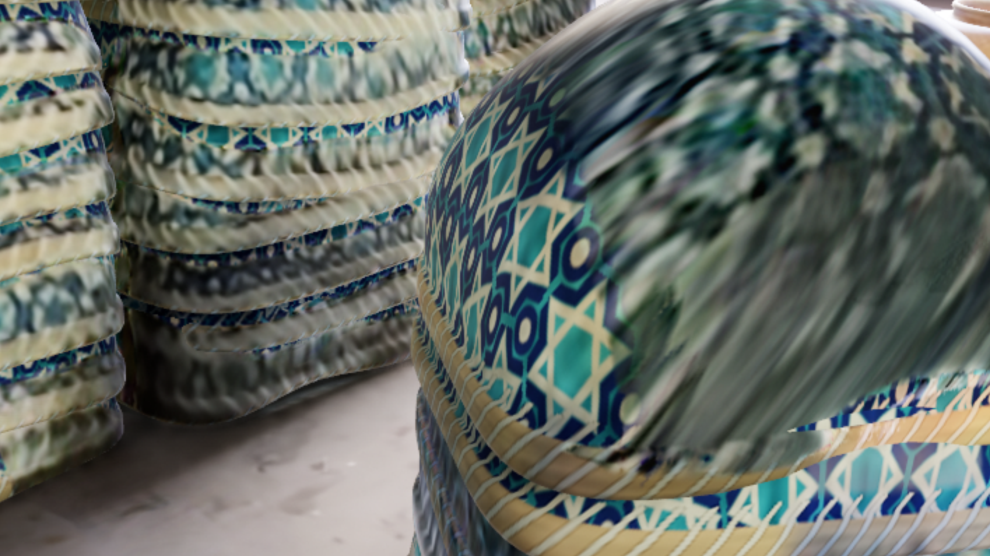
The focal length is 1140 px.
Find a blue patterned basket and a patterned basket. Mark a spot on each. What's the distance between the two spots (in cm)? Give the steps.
Blue patterned basket: at (750, 535), depth ≈ 32.9 cm
Patterned basket: at (638, 330), depth ≈ 30.6 cm
Offset in the image plane ≈ 6.7 cm
Depth offset = 32.9 − 30.6 = 2.3 cm
Total distance = √(offset in the image plane² + depth offset²) = √(6.7² + 2.3²) = 7.1 cm
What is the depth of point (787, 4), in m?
0.336
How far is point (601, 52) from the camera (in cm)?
34.5
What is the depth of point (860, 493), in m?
0.339
